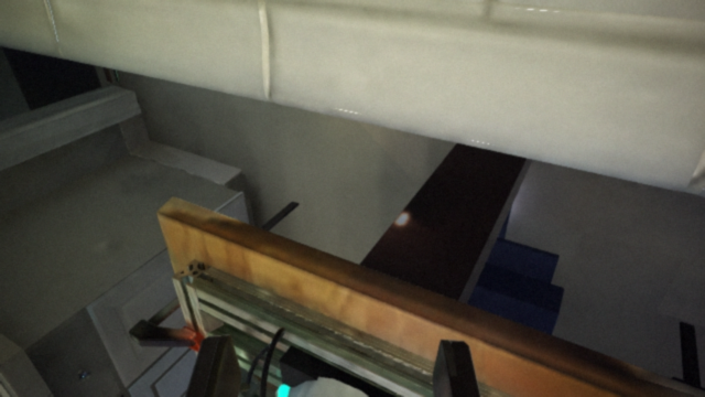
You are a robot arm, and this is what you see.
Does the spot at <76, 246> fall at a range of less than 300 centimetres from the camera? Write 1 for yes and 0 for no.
1
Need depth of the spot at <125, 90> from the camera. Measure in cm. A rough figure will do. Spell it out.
One hundred seventy-six centimetres.
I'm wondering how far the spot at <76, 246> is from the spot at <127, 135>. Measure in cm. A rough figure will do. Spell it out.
Sixty centimetres.
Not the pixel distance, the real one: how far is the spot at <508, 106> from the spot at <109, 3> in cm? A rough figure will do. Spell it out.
Twenty centimetres.
